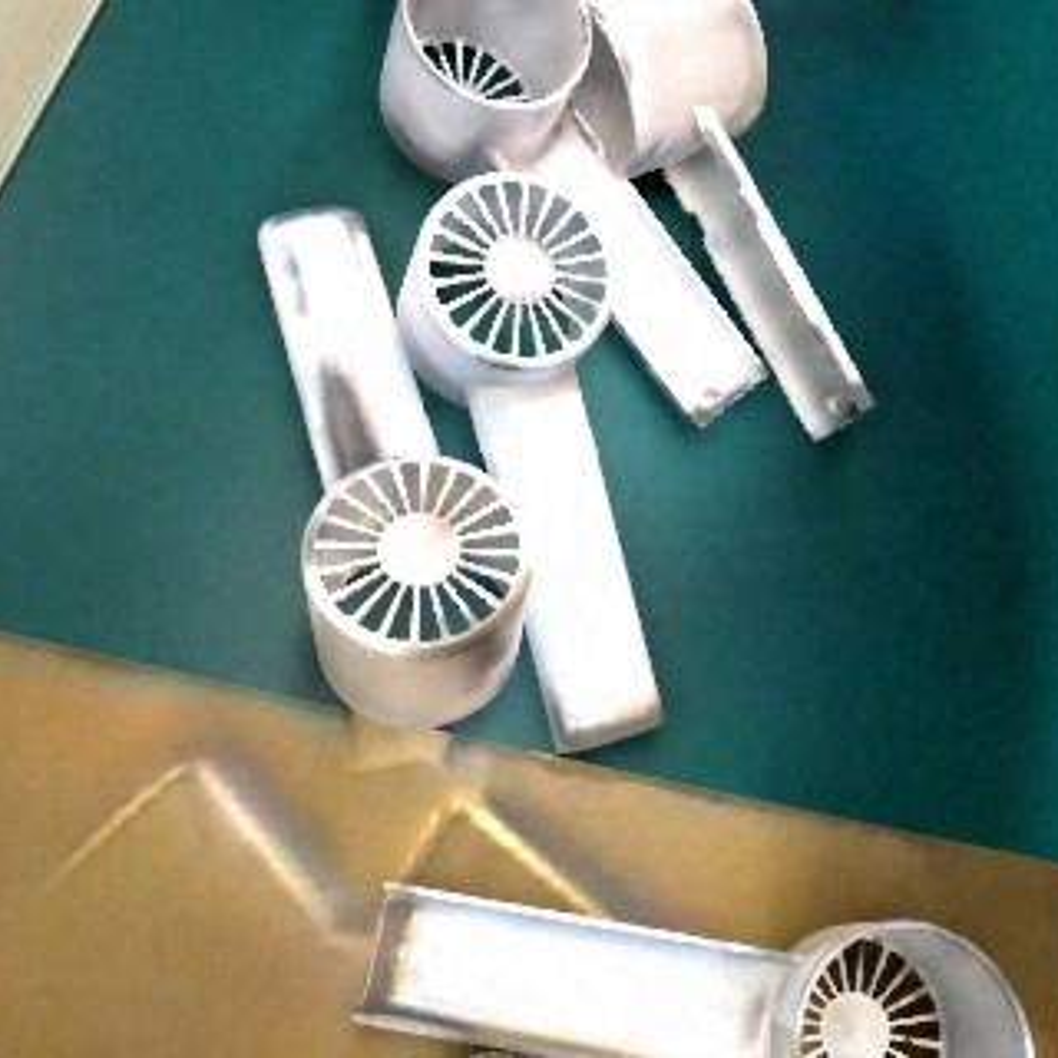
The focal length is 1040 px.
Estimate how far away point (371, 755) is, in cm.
28.9
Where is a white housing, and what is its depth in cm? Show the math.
Pixel: (748, 1000)
Edge pixels: (367, 962), (1021, 1009)
Apparent size = √((1021 - 367)² + (1009 - 962)²) = 656 px
Physical size ≈ 16.4 cm
Depth = focal length · physical size / apparent size = 1040 · 16.4 / 656 = 26.0 cm
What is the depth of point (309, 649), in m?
0.30
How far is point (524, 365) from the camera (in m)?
0.28
